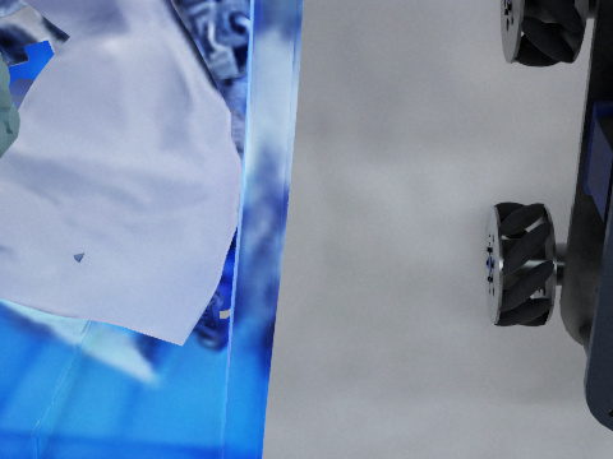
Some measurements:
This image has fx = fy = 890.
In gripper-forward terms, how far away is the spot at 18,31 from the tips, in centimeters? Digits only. 26.9
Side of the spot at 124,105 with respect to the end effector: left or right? left
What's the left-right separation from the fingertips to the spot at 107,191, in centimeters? 13.2 to the left
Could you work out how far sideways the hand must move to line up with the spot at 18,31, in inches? 6.2 to the left
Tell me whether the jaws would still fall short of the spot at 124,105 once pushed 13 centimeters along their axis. Yes.
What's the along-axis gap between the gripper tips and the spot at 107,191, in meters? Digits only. 0.265
